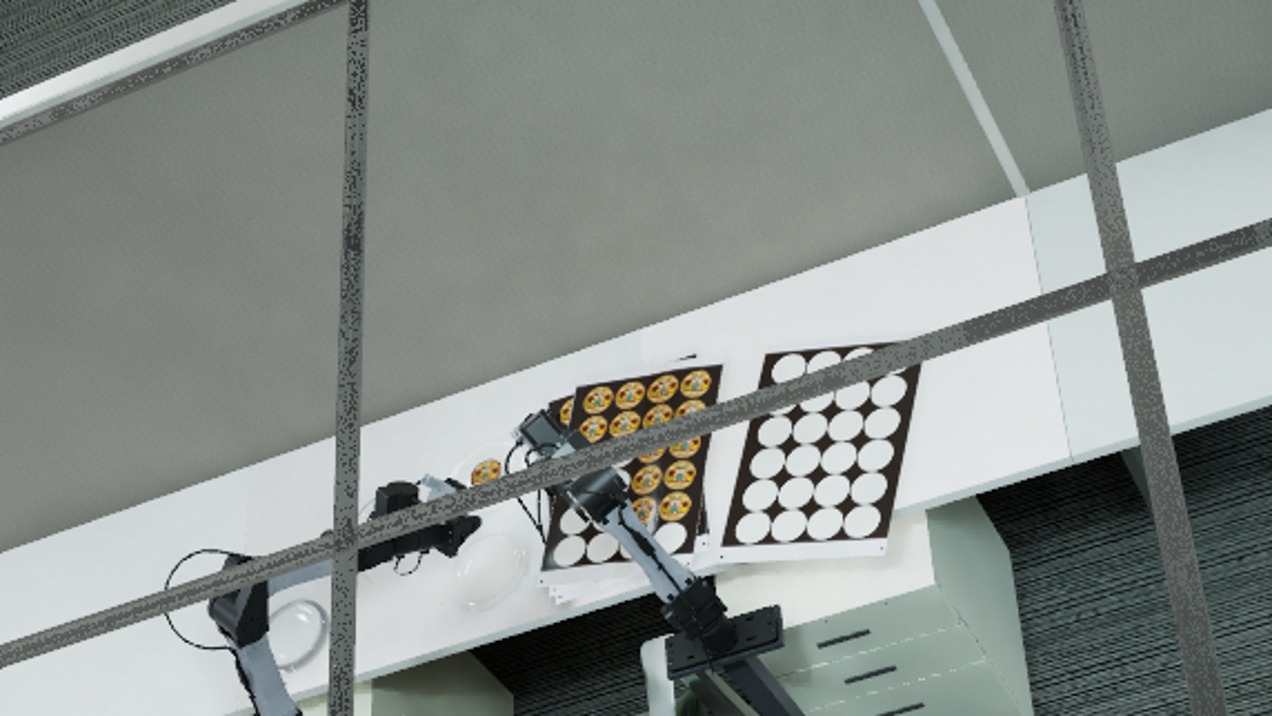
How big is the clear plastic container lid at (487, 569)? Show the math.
True span ≈ 15.1 cm
Edges: (458, 600), (517, 540)
Span in the image = √((517 - 458)² + (600 - 540)²) = 84 px
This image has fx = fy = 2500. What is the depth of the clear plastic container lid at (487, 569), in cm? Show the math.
Distance = focal length × true span / span in the image = 2500 × 15.1 / 84 = 449.4 cm
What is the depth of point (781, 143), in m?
4.25
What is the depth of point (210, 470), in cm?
489.9
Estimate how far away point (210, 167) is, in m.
4.22
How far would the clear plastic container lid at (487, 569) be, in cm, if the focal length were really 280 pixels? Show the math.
Distance = focal length × true span / span in the image = 280 × 15.1 / 84 = 50.3 cm
